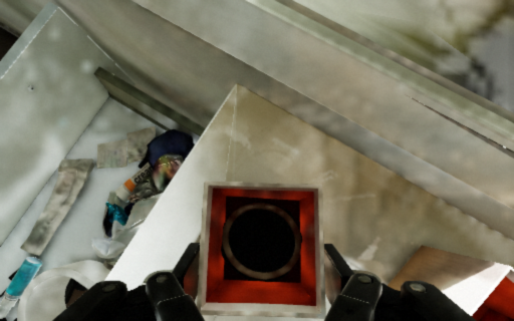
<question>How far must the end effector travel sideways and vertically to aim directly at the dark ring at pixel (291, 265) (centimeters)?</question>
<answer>Right 2.0 cm / down 1.6 cm</answer>
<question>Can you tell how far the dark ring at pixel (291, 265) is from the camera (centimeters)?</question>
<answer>About 18.6 cm</answer>
